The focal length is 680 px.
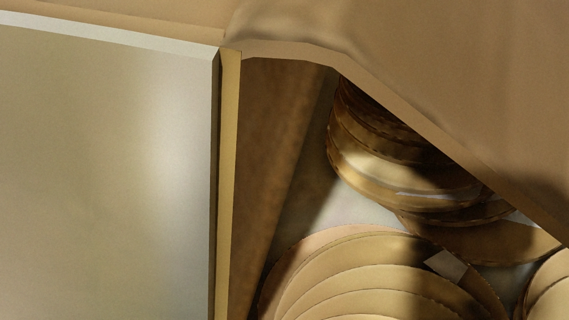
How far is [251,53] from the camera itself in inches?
3.32

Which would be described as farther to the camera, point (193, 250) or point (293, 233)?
point (293, 233)

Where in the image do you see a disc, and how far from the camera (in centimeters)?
[363, 139], 19.7 centimeters

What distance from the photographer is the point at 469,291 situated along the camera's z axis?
163mm

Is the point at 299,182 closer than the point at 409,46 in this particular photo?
No

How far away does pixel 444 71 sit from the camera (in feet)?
0.318

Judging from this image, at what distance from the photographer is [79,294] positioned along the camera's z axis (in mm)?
137

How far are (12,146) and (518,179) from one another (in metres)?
0.076

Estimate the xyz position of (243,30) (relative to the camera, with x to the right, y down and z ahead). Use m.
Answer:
(-0.005, -0.016, 0.084)

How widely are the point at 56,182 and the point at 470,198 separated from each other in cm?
11.5

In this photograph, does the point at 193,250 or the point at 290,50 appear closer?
the point at 290,50

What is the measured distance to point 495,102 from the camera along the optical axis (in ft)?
0.340

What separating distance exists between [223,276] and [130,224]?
0.020 m

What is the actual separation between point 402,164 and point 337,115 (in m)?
0.027

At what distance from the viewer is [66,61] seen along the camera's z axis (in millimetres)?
89

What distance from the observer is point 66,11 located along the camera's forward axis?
8.9 cm

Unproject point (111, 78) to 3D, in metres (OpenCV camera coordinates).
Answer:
(-0.023, -0.011, 0.089)

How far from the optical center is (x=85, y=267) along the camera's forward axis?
12.8 cm
